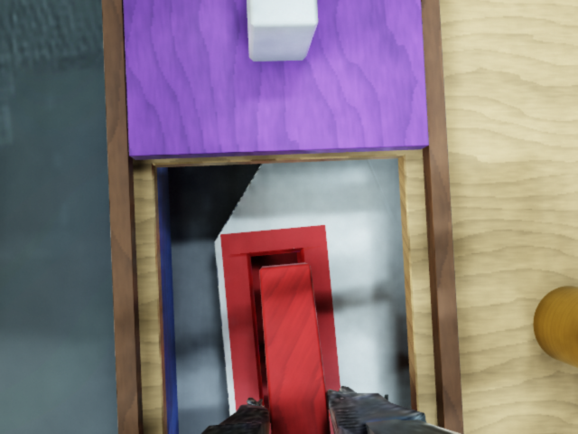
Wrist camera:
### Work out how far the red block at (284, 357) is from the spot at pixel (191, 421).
6.1 cm

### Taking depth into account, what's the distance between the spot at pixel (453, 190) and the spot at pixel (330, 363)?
6.4 cm

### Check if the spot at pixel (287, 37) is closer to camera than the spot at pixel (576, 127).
yes

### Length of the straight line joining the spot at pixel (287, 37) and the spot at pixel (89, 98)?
9.2 cm

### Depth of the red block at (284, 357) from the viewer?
13.8 cm

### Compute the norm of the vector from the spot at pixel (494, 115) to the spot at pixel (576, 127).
2.3 cm

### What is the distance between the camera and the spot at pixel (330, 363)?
17.0 cm

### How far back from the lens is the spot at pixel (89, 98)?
18.5 cm

